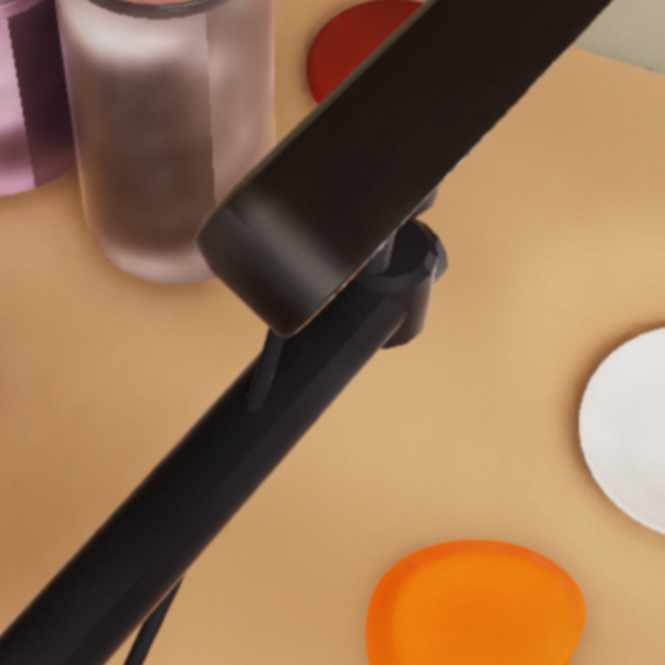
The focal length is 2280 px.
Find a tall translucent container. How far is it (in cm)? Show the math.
Location: (148, 28)
Endpoints: (60, 34), (273, 34)
Apparent size = 273 - 60 = 213 px
True size ~ 7.4 cm
Distance from the camera = focal length * true size / apparent size = 2280 * 7.4 / 213 = 79.2 cm
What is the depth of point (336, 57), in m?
0.96
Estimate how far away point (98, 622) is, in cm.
54.8
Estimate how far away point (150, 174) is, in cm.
83.4
